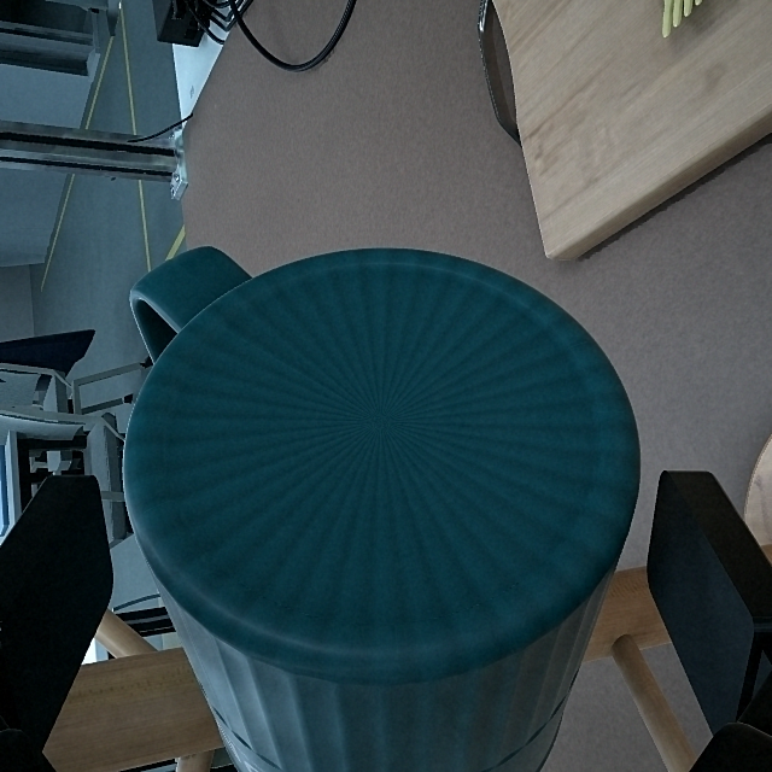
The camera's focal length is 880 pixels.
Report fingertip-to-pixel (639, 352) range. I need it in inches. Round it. 11 in.
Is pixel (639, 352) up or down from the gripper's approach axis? Down.
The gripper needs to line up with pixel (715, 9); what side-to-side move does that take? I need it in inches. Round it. 5 in to the right.
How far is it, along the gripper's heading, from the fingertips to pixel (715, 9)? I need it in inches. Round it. 10 in.
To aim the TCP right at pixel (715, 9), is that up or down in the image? Up.
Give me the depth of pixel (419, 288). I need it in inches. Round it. 6 in.
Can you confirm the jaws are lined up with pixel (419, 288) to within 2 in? Yes.
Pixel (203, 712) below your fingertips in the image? Yes.
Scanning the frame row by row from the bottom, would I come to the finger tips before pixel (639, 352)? Yes.
